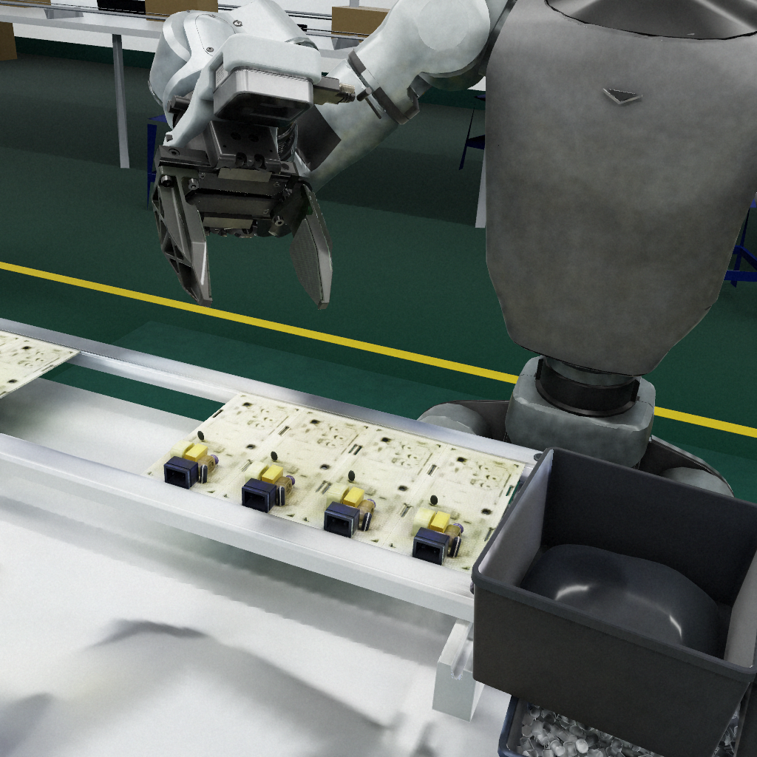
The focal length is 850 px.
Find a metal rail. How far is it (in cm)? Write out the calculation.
Pixel: (324, 549)
Edges: (230, 545), (243, 506)
Span in the image = √((243 − 230)² + (545 − 506)²) = 41 px
True span ≈ 2.8 cm
Distance = focal length × true span / span in the image = 850 × 2.8 / 41 = 58.0 cm
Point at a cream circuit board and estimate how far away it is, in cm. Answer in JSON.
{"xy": [304, 447], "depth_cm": 68.1}
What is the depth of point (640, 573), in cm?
42.3
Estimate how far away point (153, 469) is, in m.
0.643
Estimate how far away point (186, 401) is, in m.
2.252
